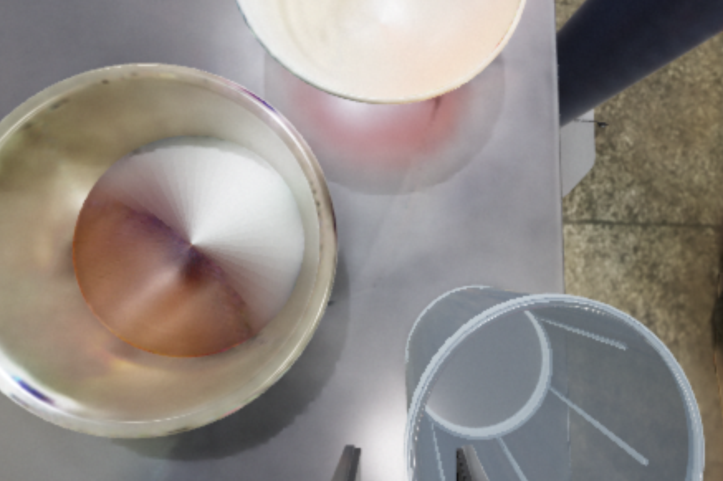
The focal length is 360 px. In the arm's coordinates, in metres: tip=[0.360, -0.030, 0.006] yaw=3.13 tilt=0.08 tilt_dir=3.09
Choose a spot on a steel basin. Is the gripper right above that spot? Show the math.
Steel basin: pixel (58, 288)
Going straight down, the gripper lands at: (406, 456)
Offset right in the picture ≈ -0.244 m
Offset up in the picture ≈ 0.067 m
Picture right, in the arm's axes = (cos(yaw), sin(yaw)) = (cos(3.13), sin(3.13)) = (-1.000, 0.012)
Picture up, in the arm's axes = (-sin(yaw), cos(yaw)) = (-0.012, -1.000)
Move = offset right × picture right + offset up × picture up = -0.244 × (-1.000, 0.012) + 0.067 × (-0.012, -1.000) = (0.243, -0.070) m
Goal = tip + move = (0.360, -0.030) + (0.243, -0.070) = (0.603, -0.100) m
Length of the move = √(0.243² + (-0.070)²) = 0.253 m
Lined up (within 0.02 m)? 0.253 ≥ 0.02, so no
